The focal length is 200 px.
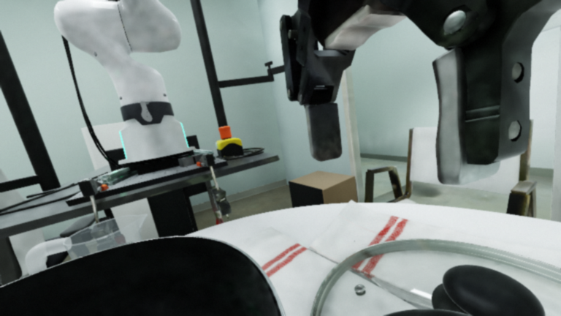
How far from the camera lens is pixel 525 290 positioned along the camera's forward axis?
0.402 ft

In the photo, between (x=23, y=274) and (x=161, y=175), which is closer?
(x=161, y=175)

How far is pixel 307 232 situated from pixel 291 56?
284 millimetres

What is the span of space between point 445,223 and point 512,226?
2.83 inches

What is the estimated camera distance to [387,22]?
8.6 centimetres

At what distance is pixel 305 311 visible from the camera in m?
0.20

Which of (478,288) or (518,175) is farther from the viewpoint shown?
(518,175)

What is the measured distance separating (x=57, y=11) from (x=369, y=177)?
3.991ft

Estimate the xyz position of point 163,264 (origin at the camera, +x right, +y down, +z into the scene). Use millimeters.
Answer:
(-102, 93, 177)

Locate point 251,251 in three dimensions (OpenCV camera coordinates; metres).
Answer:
(-0.043, 0.139, 0.301)

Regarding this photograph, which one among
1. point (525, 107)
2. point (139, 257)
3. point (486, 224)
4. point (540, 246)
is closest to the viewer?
point (525, 107)

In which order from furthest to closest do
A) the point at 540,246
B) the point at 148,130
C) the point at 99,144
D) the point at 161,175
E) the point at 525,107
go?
the point at 99,144 > the point at 148,130 > the point at 161,175 > the point at 540,246 > the point at 525,107

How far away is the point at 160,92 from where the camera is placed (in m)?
0.53

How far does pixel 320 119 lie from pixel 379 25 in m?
0.06

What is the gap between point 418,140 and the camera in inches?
43.12

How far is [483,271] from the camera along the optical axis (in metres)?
0.14

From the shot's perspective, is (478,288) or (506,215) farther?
(506,215)

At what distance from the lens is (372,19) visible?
8.2 cm

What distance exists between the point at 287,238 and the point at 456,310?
0.21 meters

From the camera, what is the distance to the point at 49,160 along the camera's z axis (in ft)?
1.94

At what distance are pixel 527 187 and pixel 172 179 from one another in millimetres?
1043

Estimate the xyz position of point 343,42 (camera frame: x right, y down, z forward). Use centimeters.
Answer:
(3.1, -5.8, 10.1)

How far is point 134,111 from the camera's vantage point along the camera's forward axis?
493 mm
